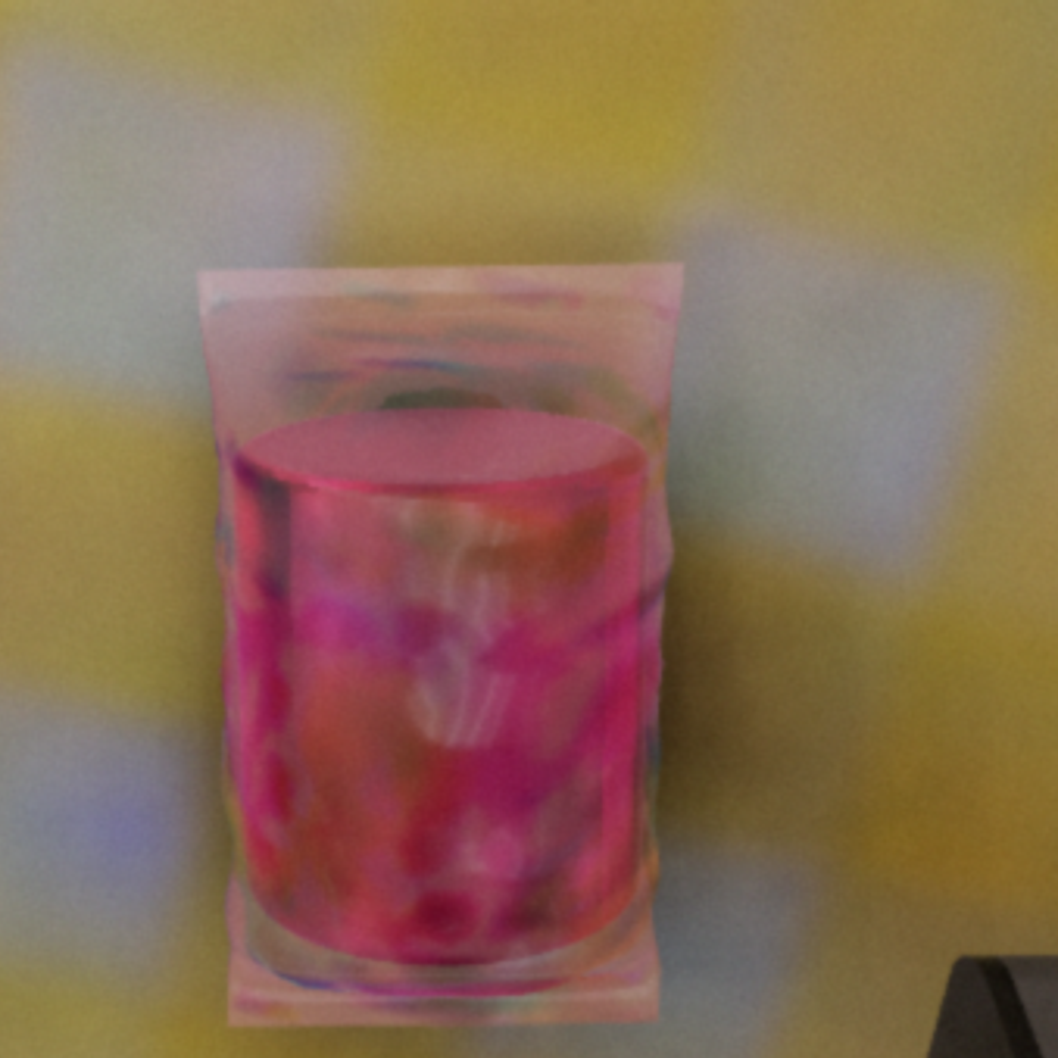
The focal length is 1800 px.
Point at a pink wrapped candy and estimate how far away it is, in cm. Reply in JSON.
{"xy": [429, 444], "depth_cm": 12.0}
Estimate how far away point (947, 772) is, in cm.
15.7
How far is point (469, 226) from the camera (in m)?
0.14
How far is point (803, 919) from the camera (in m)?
0.16
